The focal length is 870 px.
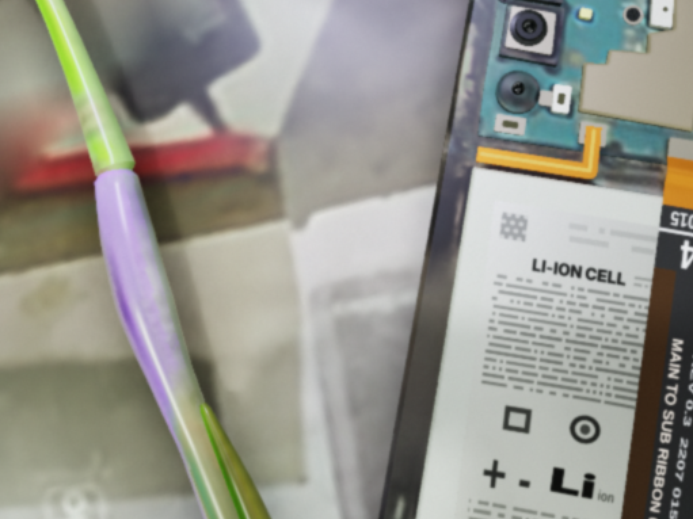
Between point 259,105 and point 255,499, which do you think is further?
point 259,105

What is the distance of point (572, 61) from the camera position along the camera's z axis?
18.2 centimetres

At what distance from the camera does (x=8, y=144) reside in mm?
187

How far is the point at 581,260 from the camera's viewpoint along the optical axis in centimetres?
17.6

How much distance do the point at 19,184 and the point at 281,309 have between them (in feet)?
0.203

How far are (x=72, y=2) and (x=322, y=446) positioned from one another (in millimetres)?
110

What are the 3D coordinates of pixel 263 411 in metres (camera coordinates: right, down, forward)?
(-0.017, 0.031, 0.179)

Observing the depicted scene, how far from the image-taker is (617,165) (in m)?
0.180

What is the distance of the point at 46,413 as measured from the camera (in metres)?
0.179

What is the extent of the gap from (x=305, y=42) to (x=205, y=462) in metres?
0.091

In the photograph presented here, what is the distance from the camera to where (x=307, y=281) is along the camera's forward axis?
0.599ft

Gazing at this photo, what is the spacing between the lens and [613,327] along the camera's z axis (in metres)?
0.174

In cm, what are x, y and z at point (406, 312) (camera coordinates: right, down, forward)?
(1.3, 1.1, 18.2)

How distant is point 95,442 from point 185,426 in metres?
0.023

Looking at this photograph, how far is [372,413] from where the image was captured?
0.179 m

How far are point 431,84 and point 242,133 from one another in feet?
0.139

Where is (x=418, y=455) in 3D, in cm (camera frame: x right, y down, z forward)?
(1.4, 3.9, 17.3)

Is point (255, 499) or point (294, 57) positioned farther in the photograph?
point (294, 57)

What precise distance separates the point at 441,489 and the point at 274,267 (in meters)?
0.057

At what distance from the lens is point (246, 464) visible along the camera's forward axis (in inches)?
7.00
